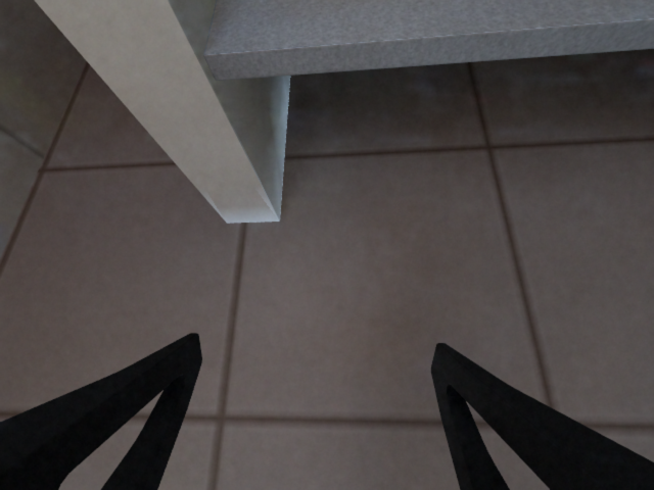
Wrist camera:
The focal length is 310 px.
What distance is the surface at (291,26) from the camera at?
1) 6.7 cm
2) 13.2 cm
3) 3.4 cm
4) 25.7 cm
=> 4)
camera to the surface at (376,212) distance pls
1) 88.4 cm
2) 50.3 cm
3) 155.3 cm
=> 2)
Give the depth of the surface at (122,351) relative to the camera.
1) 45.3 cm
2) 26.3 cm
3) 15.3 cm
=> 1)
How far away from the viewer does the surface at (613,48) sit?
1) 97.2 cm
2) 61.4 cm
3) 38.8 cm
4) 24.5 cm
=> 4)
